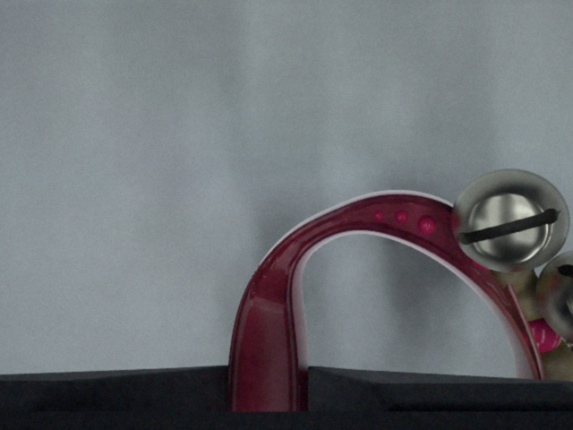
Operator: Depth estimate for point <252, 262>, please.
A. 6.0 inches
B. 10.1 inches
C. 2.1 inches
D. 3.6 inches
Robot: A.
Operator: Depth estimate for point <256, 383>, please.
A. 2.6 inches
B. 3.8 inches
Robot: B.
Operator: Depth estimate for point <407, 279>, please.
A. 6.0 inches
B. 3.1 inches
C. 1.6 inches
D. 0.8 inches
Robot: A.
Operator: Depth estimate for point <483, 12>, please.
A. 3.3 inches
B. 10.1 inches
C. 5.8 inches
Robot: C.
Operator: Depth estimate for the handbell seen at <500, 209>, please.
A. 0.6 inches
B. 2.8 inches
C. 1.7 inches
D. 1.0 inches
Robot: B.
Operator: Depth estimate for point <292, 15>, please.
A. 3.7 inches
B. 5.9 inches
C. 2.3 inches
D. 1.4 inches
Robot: B.
